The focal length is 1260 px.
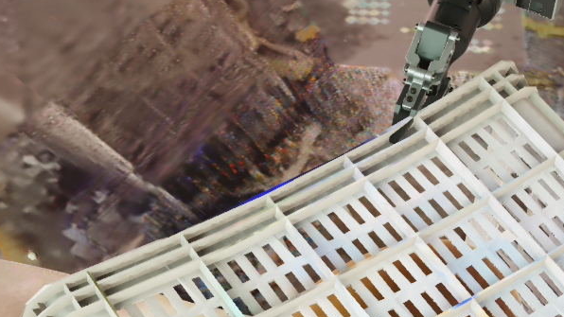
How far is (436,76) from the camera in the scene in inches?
45.18

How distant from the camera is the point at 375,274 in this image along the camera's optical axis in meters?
1.033

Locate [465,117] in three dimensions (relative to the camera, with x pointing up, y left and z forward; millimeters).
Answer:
(37, -167, 1151)

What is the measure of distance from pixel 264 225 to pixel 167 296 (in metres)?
0.107

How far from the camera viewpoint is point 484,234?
136.5 cm

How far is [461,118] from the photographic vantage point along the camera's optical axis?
1.150m

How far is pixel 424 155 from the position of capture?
44.04 inches

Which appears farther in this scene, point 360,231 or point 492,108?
point 492,108

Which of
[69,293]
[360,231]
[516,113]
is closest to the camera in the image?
[69,293]

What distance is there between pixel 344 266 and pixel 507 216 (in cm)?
14.9

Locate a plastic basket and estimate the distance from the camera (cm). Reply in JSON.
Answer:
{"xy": [563, 274], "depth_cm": 103.3}

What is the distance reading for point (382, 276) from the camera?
1165 mm

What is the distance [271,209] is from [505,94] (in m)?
0.266

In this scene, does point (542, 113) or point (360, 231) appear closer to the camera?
point (360, 231)

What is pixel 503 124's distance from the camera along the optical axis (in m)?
1.242

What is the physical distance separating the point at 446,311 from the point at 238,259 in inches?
6.86

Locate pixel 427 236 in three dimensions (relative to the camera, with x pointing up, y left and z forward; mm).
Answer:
(-65, -122, 1058)

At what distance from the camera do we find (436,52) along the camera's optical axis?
3.774ft
